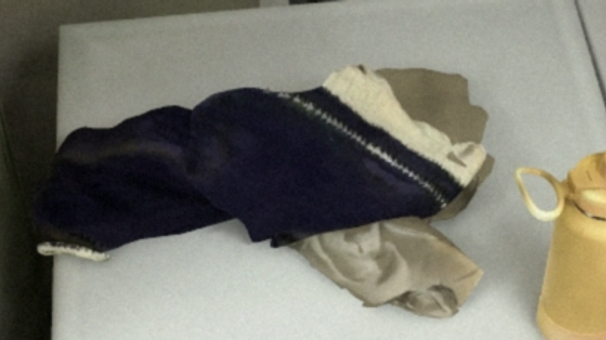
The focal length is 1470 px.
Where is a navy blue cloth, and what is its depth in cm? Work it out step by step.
Position in the image: (195, 171)
Opposite edges: (31, 212), (440, 131)
Size in the image = √((440 − 31)² + (212 − 131)²) = 417 px
Actual size ≈ 48.7 cm
Distance = focal length × actual size ÷ size in the image = 1470 × 48.7 ÷ 417 = 171.7 cm
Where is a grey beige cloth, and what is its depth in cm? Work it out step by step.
Position in the image: (416, 267)
Opposite edges: (397, 218), (442, 317)
Size in the image = √((442 − 397)² + (317 − 218)²) = 109 px
Actual size ≈ 12.3 cm
Distance = focal length × actual size ÷ size in the image = 1470 × 12.3 ÷ 109 = 165.9 cm
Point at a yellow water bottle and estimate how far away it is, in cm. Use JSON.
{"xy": [584, 312], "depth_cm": 153.4}
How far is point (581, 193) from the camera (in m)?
1.424
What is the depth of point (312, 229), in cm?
167.7
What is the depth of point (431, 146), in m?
1.672
